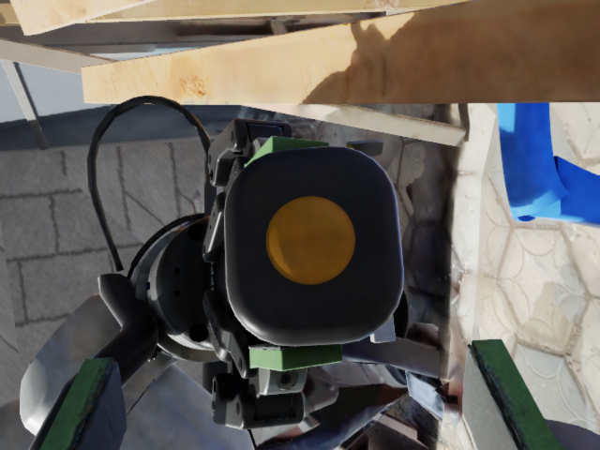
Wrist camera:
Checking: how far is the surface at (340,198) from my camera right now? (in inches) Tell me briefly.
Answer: I'd estimate 7 in.
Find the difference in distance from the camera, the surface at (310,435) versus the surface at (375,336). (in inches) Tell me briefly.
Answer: 61 in.
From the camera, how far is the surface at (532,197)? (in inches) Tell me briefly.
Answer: Maybe 19 in.
